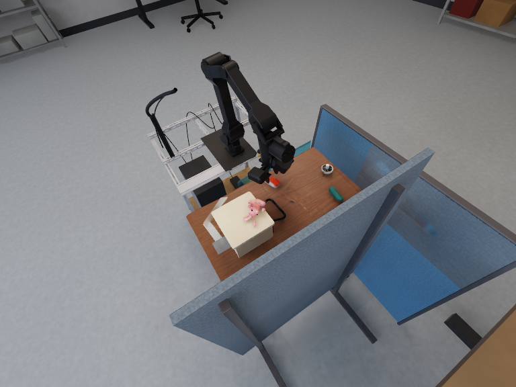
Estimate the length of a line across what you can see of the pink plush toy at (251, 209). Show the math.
True size ≈ 8.2 cm
Edge pixels: (243, 220), (259, 199)
Size in the image = √((259 - 243)² + (220 - 199)²) = 26 px
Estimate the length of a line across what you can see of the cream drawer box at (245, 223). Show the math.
True size ≈ 17.3 cm
Edge pixels: (231, 200), (259, 245)
Size in the image = √((259 - 231)² + (245 - 200)²) = 53 px
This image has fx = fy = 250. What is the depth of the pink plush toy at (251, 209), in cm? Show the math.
Depth = focal length · true size / size in the image = 250 · 8.2 / 26 = 78.8 cm
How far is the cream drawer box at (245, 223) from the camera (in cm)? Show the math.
Depth = focal length · true size / size in the image = 250 · 17.3 / 53 = 81.6 cm
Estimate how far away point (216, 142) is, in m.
1.136
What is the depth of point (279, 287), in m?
0.679
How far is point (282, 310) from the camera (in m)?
0.942
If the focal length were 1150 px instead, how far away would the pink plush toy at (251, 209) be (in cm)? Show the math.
Depth = focal length · true size / size in the image = 1150 · 8.2 / 26 = 362.7 cm
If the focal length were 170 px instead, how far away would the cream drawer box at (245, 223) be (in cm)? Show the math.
Depth = focal length · true size / size in the image = 170 · 17.3 / 53 = 55.5 cm
